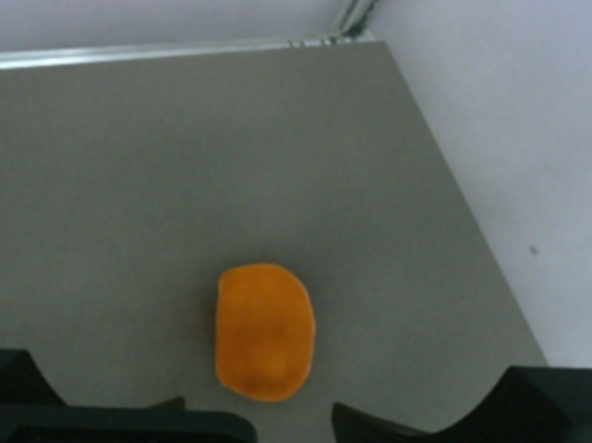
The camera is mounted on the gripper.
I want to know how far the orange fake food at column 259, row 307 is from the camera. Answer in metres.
0.167 m.
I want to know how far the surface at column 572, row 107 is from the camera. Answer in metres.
0.288 m.
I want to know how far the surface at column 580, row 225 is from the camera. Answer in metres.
0.300 m.
